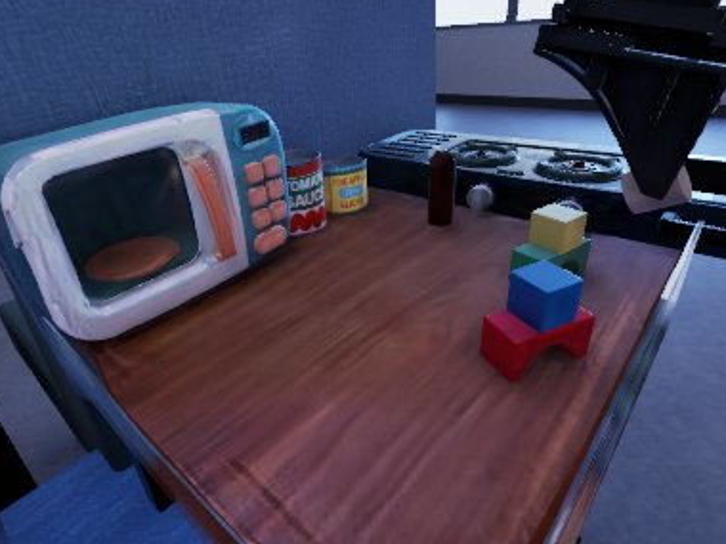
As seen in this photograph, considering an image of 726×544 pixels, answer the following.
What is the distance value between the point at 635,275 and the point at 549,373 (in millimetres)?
158

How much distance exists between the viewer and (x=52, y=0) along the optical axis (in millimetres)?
314

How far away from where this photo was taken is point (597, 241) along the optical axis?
44.8cm

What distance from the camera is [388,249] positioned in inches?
17.76

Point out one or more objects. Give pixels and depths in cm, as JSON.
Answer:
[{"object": "yellow cube", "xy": [556, 235], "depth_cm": 35.7}, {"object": "red arch", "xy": [505, 342], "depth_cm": 27.9}, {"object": "blue cube", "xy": [533, 285], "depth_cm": 27.0}, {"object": "dark red cylinder", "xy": [442, 174], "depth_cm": 46.2}, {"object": "cream cylinder", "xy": [684, 191], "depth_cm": 28.7}]

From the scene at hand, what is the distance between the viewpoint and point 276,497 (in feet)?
0.727

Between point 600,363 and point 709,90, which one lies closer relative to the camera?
point 709,90

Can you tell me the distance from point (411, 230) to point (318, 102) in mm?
218

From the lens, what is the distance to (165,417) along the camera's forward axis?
10.49 inches

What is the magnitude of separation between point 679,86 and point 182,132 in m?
0.319

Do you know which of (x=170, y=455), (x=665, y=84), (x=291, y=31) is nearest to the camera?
(x=170, y=455)

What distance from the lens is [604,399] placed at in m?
0.274

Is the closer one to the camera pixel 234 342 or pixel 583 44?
pixel 583 44

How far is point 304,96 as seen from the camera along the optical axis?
1.771 ft

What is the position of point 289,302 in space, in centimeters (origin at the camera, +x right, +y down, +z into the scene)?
(-6.4, 2.6, 37.2)

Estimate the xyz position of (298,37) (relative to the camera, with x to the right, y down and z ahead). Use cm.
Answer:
(-7.7, -27.8, 50.6)

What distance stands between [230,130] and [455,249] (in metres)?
0.240

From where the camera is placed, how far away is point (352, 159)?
56.0cm
